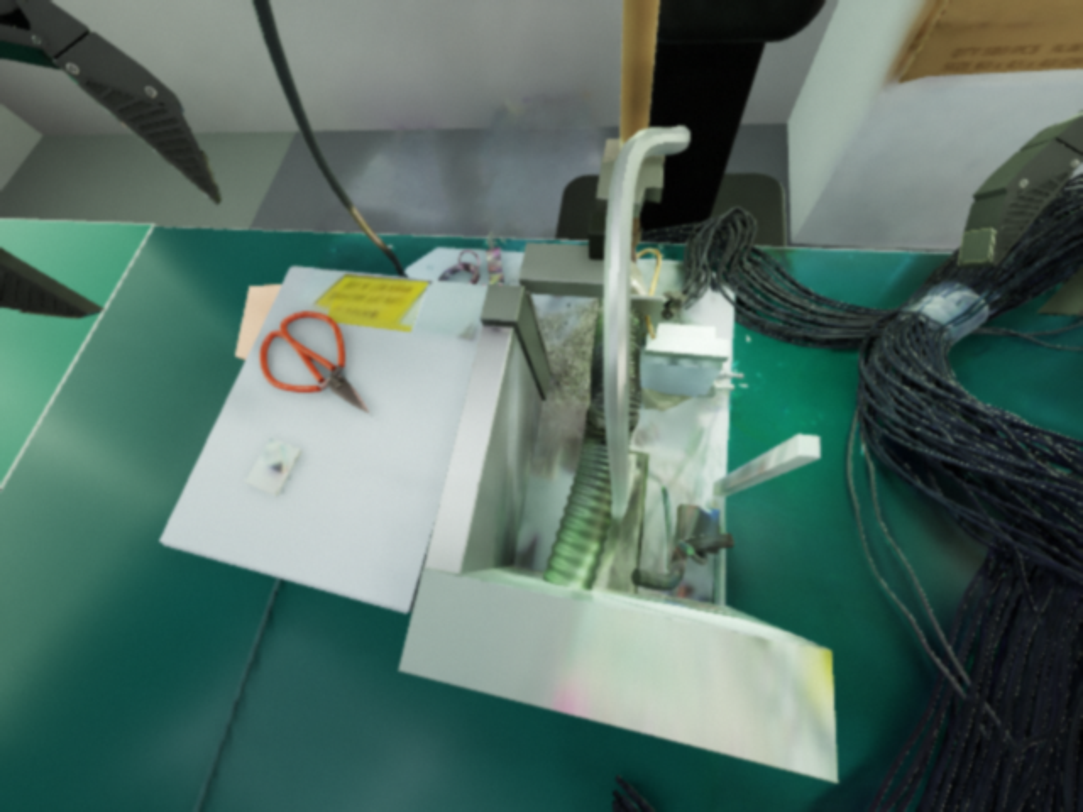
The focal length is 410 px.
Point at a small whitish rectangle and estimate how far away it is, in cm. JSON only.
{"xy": [276, 476], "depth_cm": 28.2}
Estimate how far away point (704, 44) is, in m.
0.566
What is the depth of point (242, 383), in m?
0.317
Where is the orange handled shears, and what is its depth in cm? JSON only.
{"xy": [342, 391], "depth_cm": 29.3}
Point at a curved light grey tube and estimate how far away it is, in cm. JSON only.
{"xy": [623, 175], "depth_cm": 13.9}
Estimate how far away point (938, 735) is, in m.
0.315
